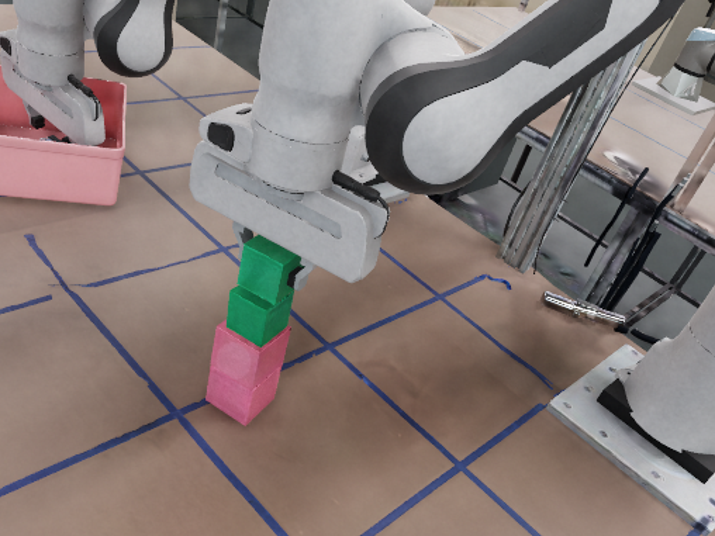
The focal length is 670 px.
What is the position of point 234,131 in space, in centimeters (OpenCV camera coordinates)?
(-10.8, -11.8, 60.2)

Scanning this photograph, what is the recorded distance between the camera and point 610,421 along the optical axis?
36.07 inches

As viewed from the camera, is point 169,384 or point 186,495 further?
point 169,384

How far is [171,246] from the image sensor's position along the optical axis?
1.01 meters

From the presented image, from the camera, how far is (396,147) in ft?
1.61

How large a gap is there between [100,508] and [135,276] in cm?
37.2

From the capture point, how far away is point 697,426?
0.85m

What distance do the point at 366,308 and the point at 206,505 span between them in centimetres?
41.7

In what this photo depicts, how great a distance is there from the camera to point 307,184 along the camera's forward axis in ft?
1.95

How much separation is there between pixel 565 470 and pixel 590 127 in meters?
0.53

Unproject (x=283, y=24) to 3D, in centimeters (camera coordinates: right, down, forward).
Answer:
(-5.6, -18.3, 52.6)

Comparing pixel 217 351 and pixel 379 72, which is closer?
pixel 379 72

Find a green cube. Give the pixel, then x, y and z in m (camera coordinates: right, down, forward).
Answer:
(272, 320), at (-0.088, 0.055, 0.700)

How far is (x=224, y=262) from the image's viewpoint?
3.315 ft

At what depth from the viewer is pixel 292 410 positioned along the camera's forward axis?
805mm

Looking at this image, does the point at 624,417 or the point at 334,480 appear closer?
the point at 334,480

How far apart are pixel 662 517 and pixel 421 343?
1.254ft

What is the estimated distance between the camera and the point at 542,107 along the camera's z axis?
1.644 feet

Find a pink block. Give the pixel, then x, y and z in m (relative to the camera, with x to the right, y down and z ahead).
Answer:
[244, 359], at (-0.121, 0.098, 0.717)
